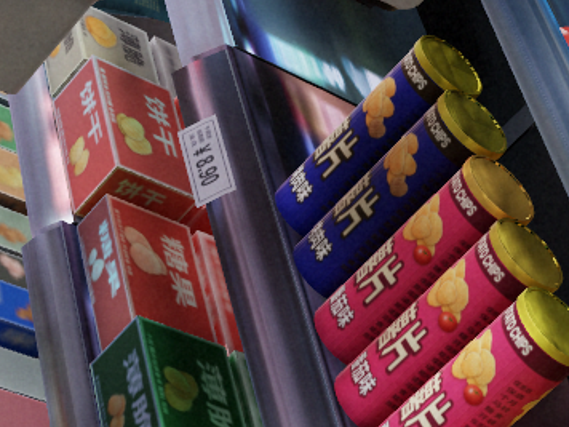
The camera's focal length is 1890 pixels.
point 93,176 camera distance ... 6.7 feet
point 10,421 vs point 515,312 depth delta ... 2.6 feet
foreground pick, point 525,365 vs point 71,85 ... point 525,365
